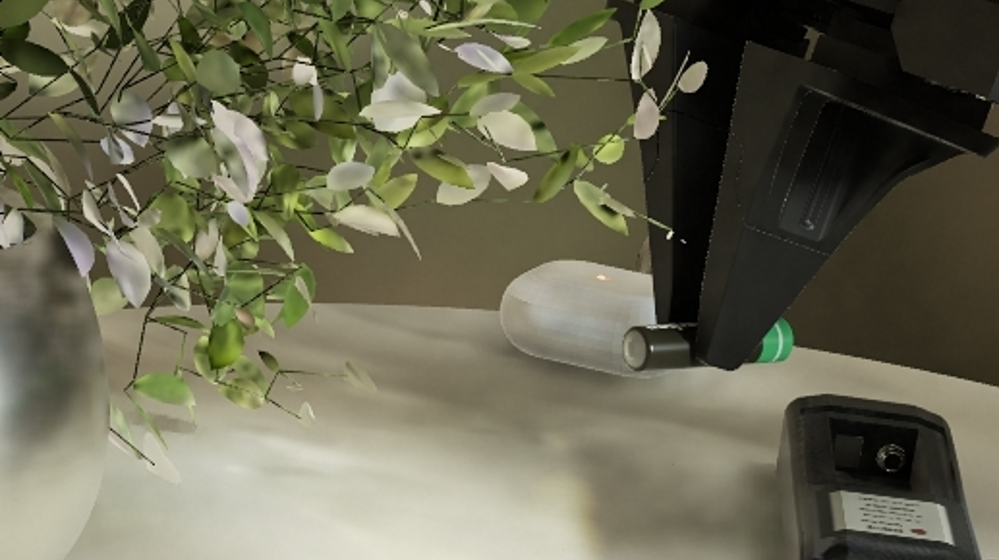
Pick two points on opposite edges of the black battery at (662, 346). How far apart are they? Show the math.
Physical size: about 1.7 cm
Edge pixels: (622, 350), (695, 344)
Size in the image = sqrt((695 - 622)^2 + (350 - 344)^2) = 73 px
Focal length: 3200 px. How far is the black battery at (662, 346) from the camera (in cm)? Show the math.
Depth = focal length * physical size / size in the image = 3200 * 1.7 / 73 = 74.5 cm
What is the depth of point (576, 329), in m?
0.852
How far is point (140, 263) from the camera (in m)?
0.621
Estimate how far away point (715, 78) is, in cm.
71.6
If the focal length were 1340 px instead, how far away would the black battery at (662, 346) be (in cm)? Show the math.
Depth = focal length * physical size / size in the image = 1340 * 1.7 / 73 = 31.2 cm
